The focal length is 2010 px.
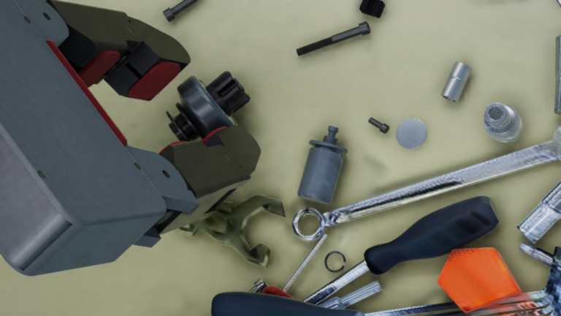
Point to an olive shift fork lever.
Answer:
[231,225]

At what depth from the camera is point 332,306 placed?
4.226 ft

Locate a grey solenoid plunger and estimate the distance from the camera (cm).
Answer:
(324, 154), 130.0 cm

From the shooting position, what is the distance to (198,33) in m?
1.371

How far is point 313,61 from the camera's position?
134.3 cm

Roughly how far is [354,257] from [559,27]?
0.200m

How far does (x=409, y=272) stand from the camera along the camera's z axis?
4.240 feet

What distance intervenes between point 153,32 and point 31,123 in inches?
9.86

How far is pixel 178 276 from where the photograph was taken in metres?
1.334

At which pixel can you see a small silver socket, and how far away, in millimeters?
[463, 72], 1301 millimeters

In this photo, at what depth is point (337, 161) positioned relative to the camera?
1.303m

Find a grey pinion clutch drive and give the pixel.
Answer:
[196,123]

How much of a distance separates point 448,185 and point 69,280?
26.6 cm

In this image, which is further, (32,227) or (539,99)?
(539,99)

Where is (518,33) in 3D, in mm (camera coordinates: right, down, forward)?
(155, -81, 1309)

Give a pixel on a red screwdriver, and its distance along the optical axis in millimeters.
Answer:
(268, 290), 1293 millimeters

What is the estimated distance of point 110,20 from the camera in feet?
4.129

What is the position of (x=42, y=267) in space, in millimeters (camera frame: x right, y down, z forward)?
(-124, 57, 1048)

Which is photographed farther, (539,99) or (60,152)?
(539,99)

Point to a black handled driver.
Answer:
(463, 224)

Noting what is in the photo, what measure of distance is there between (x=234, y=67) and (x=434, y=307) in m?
0.221

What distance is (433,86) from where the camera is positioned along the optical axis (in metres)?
1.317

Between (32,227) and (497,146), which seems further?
(497,146)
